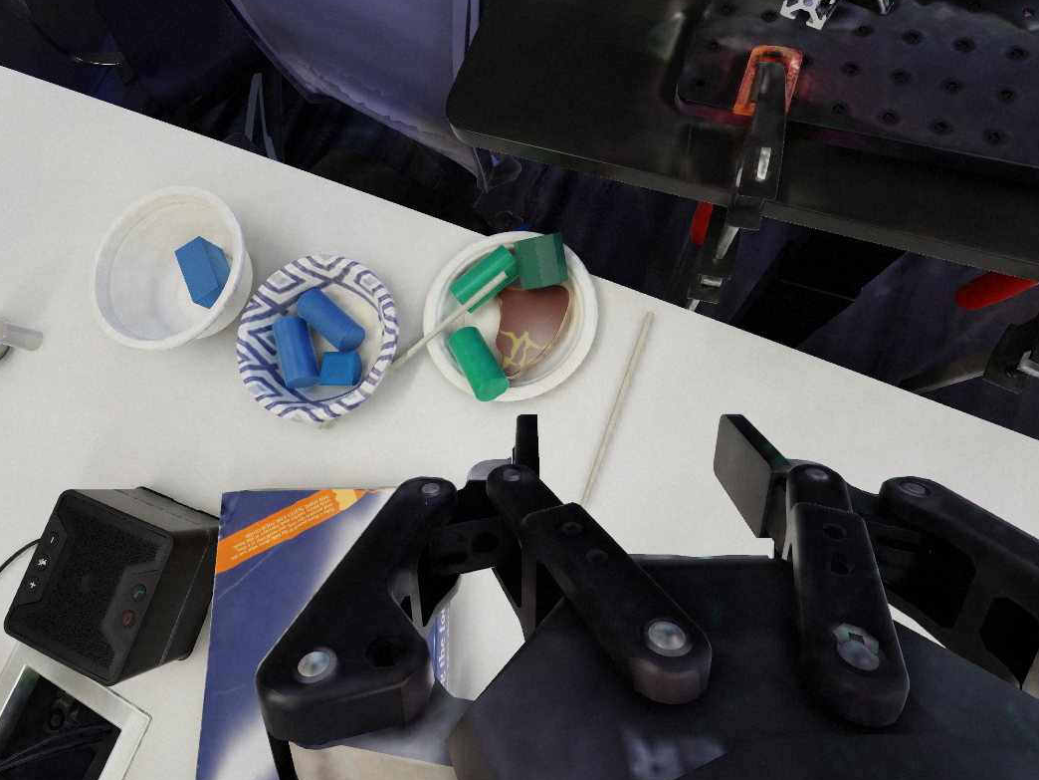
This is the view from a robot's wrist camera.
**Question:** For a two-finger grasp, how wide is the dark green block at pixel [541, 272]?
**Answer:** around 0.040 m

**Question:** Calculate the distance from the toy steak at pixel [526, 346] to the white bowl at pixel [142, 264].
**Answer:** around 0.391 m

